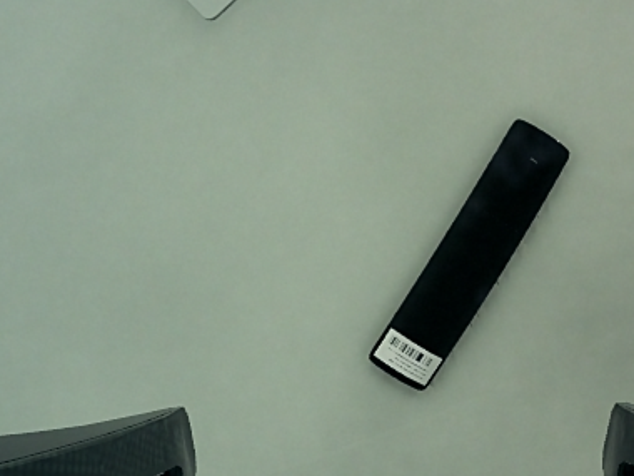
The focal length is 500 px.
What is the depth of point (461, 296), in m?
0.247
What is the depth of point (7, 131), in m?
0.283
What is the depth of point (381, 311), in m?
0.262
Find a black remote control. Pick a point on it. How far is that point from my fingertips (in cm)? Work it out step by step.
Where the fingertips would meet: pixel (398, 451), depth ≈ 8.1 cm
Black remote control: pixel (471, 248), depth ≈ 24.7 cm
Forward = object depth − fingertip depth = 24.7 − 8.1 = 16.6 cm
Right of the fingertips ≈ 4.2 cm
Down from the fingertips ≈ -2.3 cm
Distance = √(forward² + right² + down²) = √(16.6² + 4.2² + (-2.3)²) = 17.3 cm
